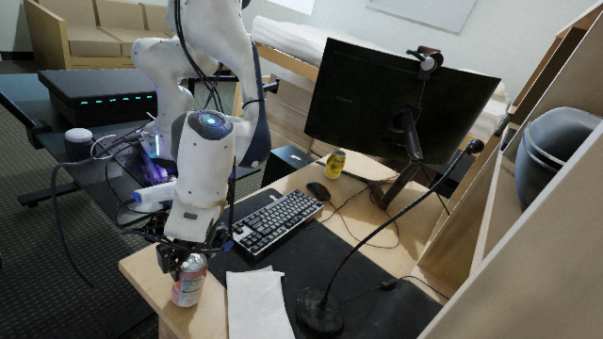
- How far is point (285, 315) from where the picture was taken?
- 68.3 centimeters
- farther from camera: the black computer mouse at pixel (320, 191) than the black desk lamp at pixel (330, 310)?
- yes
- What's the additional depth of the computer monitor at pixel (387, 94) compared with point (496, 232)?
- 81.9 centimeters
- the dark rectangular box at pixel (114, 86) or point (169, 314) nearer to camera
- point (169, 314)
- Quick sanity check: point (459, 278) more than 200 centimeters out from the camera?
- no
- As seen in the photo, which lies farther from the camera: point (406, 139) or point (524, 246)?
- point (406, 139)
- What's the depth of point (426, 251) in this frame?
- 89.6 centimeters
- dist the computer monitor at pixel (387, 94) to the dark rectangular box at pixel (114, 86)?
- 113.4 centimeters
